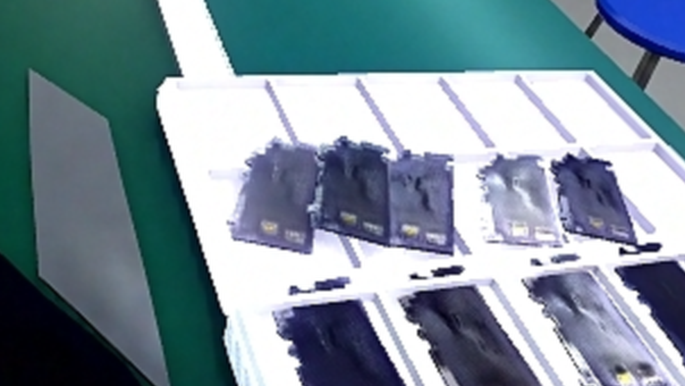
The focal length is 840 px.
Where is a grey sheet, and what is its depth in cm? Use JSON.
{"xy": [107, 269], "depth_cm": 50.8}
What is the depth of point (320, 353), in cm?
45.2
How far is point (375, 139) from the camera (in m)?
0.639
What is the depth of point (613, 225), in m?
0.595
